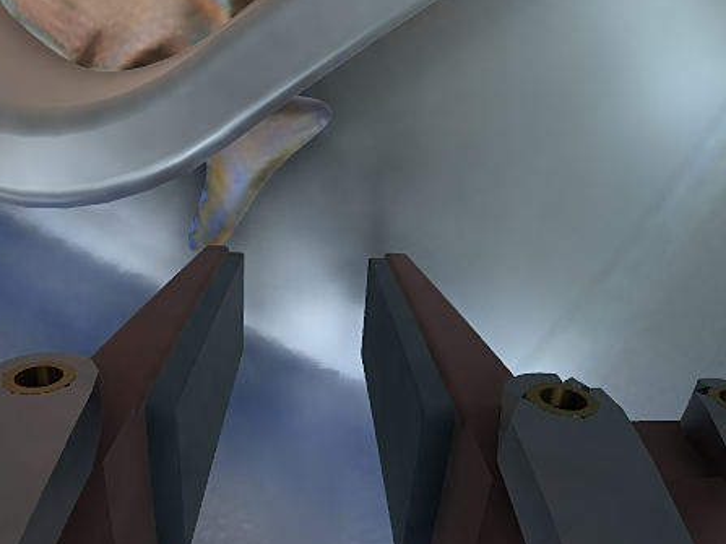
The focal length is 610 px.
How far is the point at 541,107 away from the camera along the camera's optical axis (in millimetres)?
121

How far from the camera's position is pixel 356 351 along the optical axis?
0.429 ft

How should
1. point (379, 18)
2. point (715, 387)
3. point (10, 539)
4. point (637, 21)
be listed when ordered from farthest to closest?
point (637, 21), point (379, 18), point (715, 387), point (10, 539)

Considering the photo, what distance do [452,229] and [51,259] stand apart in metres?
0.087

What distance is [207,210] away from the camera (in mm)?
114

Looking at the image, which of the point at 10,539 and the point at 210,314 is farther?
the point at 210,314

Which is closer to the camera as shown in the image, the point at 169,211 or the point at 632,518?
the point at 632,518

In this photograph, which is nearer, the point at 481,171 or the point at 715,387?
the point at 715,387

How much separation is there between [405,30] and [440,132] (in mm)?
22

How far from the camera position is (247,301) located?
0.416 feet

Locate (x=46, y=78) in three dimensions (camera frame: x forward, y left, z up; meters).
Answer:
(0.083, 0.049, 0.032)

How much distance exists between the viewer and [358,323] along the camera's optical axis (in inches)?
5.09

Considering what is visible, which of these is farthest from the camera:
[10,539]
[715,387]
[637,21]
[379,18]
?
[637,21]

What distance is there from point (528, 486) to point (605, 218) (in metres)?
0.104

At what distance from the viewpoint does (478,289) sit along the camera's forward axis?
0.423ft

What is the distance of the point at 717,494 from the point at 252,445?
109 mm

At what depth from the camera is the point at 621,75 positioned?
11.9cm

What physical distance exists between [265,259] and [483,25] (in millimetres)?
66

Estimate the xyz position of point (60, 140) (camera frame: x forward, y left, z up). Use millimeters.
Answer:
(72, 39, 18)

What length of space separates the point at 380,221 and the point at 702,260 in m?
0.078

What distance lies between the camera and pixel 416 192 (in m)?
0.123

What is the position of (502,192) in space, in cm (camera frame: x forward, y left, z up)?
(12.4, -2.9, 1.7)

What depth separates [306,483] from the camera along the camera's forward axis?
0.138m
